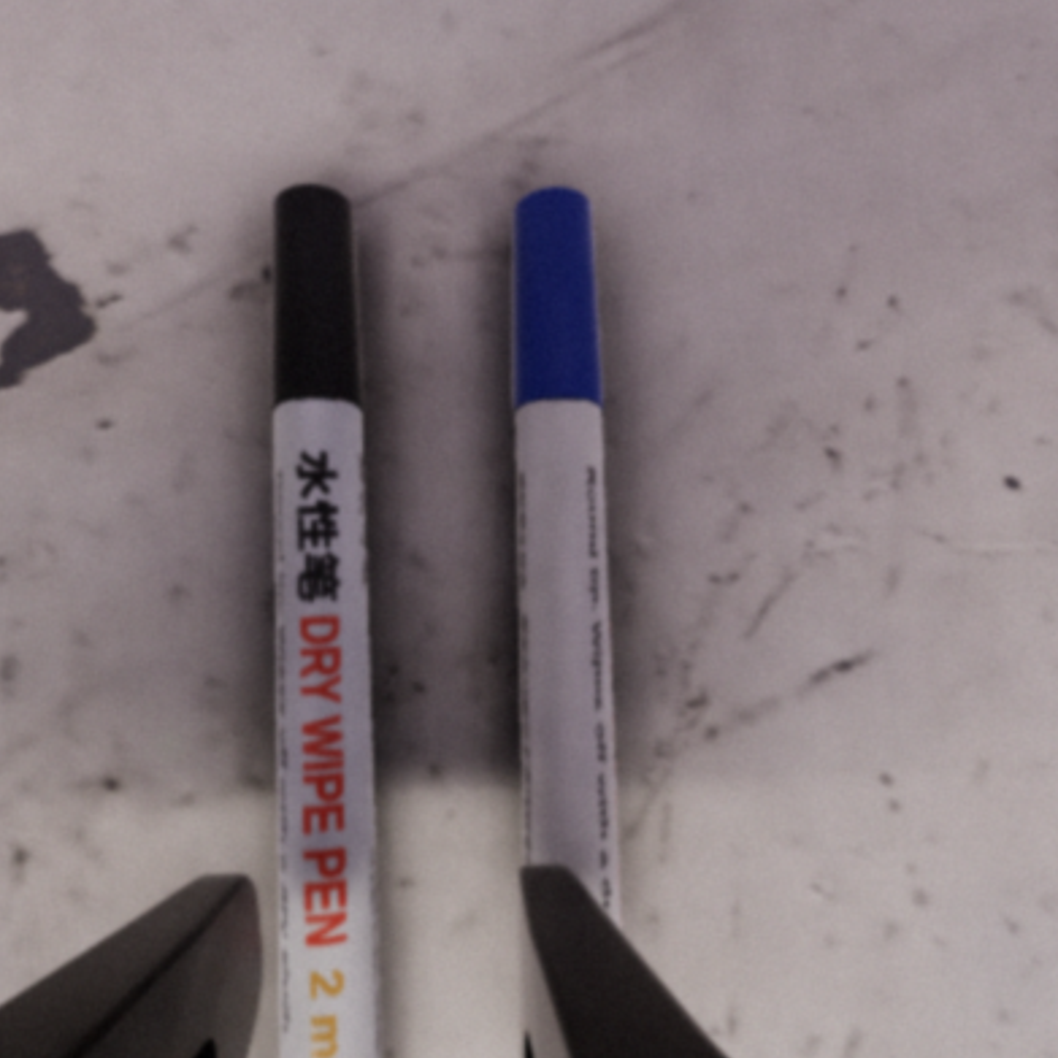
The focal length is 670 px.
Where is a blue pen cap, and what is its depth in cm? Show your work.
Location: (542, 372)
Edges: (511, 302), (597, 297)
Apparent span = √((597 − 511)² + (302 − 297)²) = 86 px
True span ≈ 1.3 cm
Depth = focal length × true span / apparent span = 670 × 1.3 / 86 = 10.1 cm
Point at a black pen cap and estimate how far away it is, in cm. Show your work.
Location: (323, 271)
Edges: (270, 299), (356, 299)
Apparent span = 356 − 270 = 86 px
True span ≈ 1.3 cm
Depth = focal length × true span / apparent span = 670 × 1.3 / 86 = 10.1 cm
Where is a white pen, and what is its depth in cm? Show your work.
Location: (309, 661)
Edges: (278, 777), (372, 775)
Apparent span = √((372 − 278)² + (777 − 775)²) = 94 px
True span ≈ 1.2 cm
Depth = focal length × true span / apparent span = 670 × 1.2 / 94 = 8.6 cm
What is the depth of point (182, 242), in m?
0.115
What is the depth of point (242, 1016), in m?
0.066
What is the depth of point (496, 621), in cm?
10.6
